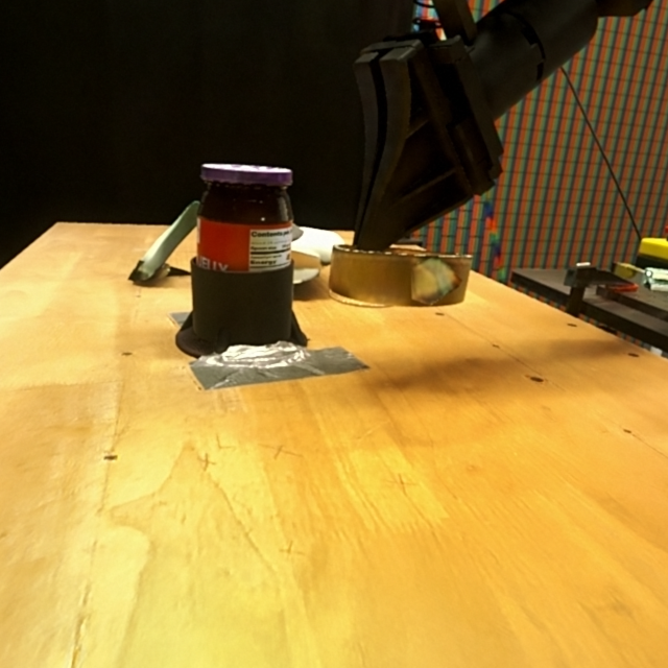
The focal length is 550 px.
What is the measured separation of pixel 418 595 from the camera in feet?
0.682

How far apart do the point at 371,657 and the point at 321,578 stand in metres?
0.035

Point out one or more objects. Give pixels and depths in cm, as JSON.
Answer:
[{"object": "white headset", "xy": [183, 225], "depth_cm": 56.7}, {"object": "jar", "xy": [234, 242], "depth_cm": 37.9}]

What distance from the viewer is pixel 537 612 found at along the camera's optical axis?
0.676 ft

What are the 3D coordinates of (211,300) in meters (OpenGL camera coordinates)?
(-0.089, 0.025, -0.393)

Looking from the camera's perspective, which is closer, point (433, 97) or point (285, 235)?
point (433, 97)

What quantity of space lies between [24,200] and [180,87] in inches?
13.01

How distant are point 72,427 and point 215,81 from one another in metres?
0.844

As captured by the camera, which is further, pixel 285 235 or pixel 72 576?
pixel 285 235

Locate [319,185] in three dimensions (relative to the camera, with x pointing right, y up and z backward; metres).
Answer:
(-0.030, 0.310, -1.127)

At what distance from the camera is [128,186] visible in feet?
3.108

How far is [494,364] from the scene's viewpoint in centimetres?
43.8

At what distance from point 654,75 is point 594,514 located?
61.95 inches

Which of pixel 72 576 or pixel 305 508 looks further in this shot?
pixel 305 508

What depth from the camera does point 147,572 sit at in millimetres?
205

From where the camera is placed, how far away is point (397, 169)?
0.336 metres

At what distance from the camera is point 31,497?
23.8 centimetres

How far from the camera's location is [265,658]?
17.7 centimetres
